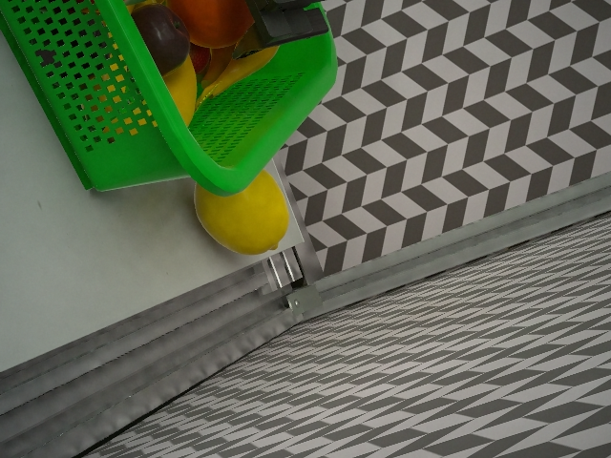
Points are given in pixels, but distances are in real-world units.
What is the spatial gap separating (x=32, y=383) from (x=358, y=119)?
517 millimetres

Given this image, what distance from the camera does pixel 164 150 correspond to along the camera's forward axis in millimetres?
907

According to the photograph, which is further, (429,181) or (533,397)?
(429,181)

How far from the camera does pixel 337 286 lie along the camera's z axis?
4.215ft

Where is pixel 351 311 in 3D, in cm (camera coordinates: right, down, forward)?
(4.1, 7.2, 124.1)

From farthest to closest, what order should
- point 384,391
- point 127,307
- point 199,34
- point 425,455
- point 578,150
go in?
1. point 578,150
2. point 199,34
3. point 127,307
4. point 384,391
5. point 425,455

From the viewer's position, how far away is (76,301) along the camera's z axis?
2.951 ft

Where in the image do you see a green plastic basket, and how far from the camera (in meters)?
(212, 139), 1.020 meters

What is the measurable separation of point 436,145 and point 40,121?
1.437 ft

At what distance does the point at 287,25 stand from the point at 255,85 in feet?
0.527

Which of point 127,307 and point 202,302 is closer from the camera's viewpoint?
point 127,307

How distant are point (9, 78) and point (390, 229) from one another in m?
0.467

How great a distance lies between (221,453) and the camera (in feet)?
2.354

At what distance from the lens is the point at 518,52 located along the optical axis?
1225 mm

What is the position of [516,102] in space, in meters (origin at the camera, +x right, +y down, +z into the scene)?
(0.184, -0.110, 1.231)

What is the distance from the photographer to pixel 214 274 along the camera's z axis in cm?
108.6

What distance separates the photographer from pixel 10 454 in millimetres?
858

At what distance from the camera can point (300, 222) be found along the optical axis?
1.302 metres
